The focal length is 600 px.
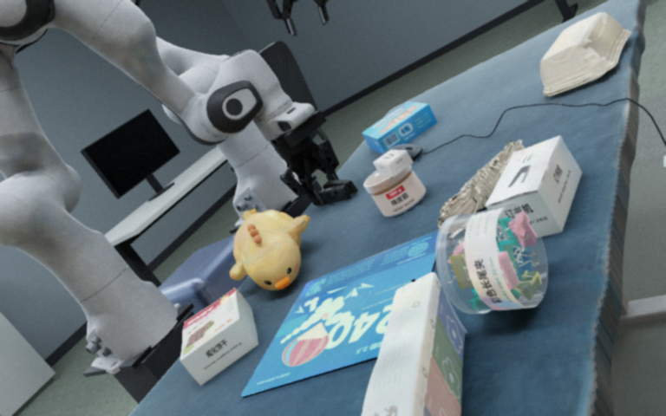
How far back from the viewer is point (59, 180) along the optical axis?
1.081 meters

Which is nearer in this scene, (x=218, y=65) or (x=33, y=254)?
(x=33, y=254)

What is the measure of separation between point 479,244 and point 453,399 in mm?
133

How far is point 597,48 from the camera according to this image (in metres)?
0.954

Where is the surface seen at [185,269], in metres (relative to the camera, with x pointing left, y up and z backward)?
(0.340, -0.141, -1.380)

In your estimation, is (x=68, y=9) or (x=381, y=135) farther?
(x=381, y=135)

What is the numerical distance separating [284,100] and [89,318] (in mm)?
552

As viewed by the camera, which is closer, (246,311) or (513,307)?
(513,307)

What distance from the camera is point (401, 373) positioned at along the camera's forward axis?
442 mm

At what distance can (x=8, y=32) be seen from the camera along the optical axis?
930 millimetres

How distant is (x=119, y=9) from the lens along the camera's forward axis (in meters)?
1.020

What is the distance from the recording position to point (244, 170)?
144.1cm

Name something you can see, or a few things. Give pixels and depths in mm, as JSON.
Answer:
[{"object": "blue cookie box", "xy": [394, 132], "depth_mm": 1297}, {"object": "yellow plush toy", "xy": [266, 237], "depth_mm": 949}, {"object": "beige lidded food container", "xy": [602, 36], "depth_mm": 983}]

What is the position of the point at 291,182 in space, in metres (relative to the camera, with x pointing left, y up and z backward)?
(0.083, 0.052, -1.209)

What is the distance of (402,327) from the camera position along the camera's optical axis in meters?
0.504

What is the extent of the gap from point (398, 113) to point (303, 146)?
0.290 metres

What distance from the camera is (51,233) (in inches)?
40.03
